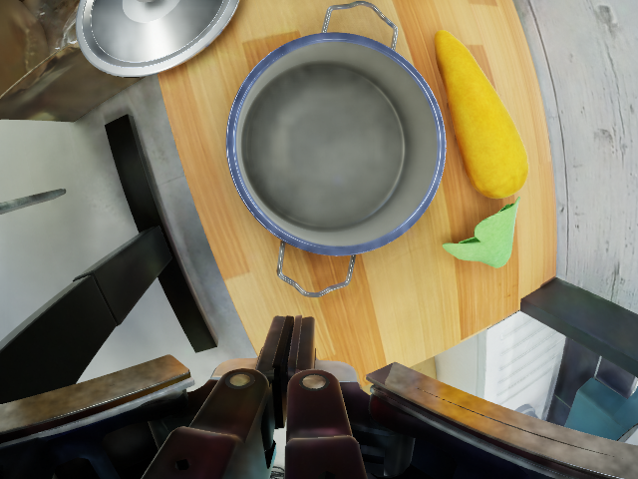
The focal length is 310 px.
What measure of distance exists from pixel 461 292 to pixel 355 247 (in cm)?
10.5

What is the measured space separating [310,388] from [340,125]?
130 millimetres

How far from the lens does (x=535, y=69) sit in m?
0.168

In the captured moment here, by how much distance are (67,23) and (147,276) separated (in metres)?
0.688

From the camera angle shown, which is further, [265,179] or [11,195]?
[11,195]

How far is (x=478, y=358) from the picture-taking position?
232 millimetres

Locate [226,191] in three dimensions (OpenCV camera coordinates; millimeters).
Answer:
(-47, -24, 152)

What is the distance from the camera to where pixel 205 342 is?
734 mm

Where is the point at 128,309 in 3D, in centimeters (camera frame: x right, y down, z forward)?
(-28.3, 10.4, 39.7)

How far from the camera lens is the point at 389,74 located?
13.6 centimetres

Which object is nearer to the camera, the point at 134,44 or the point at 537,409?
the point at 134,44

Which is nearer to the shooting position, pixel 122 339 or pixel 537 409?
pixel 537 409

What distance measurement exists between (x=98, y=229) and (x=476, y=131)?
0.812 metres

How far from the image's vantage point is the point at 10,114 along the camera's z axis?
296mm

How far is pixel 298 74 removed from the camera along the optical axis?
14.4 centimetres

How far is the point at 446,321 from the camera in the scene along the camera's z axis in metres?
0.199

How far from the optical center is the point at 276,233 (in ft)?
0.423

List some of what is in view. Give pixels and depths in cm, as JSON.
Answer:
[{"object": "gray pot", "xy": [330, 125], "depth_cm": 15.3}, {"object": "toy carrot", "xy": [494, 139], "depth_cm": 14.1}]
